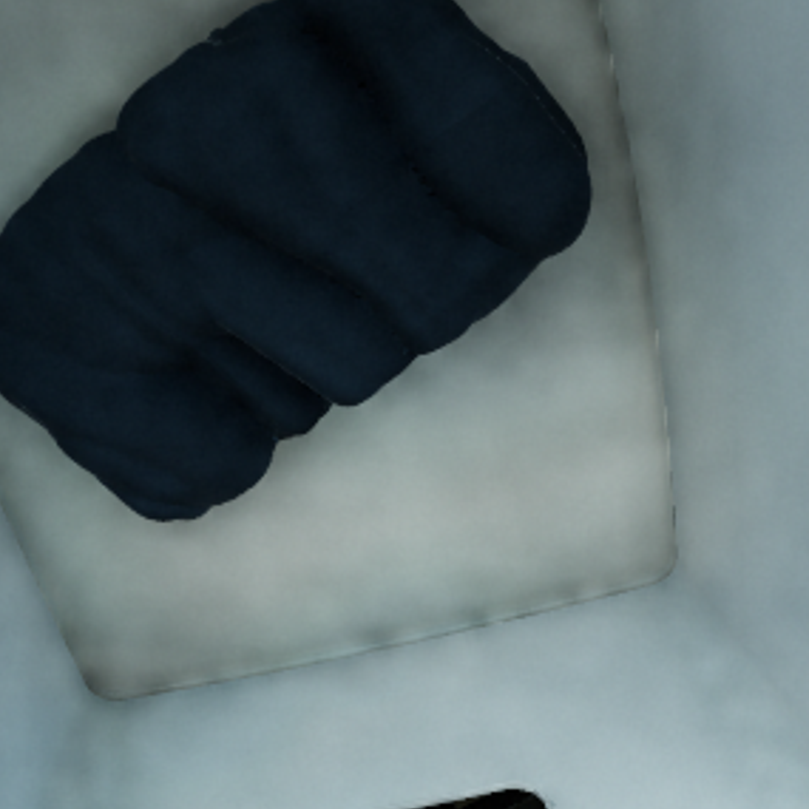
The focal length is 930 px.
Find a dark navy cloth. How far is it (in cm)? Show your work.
Pixel: (202, 333)
Edges: (146, 82), (387, 382)
Apparent span = sqrt((387 - 146)^2 + (382 - 82)^2) = 385 px
Physical span: about 12.1 cm
Distance = focal length * physical span / apparent span = 930 * 12.1 / 385 = 29.2 cm
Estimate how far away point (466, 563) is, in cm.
37.7
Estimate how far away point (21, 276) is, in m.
0.290
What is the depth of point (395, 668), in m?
0.380
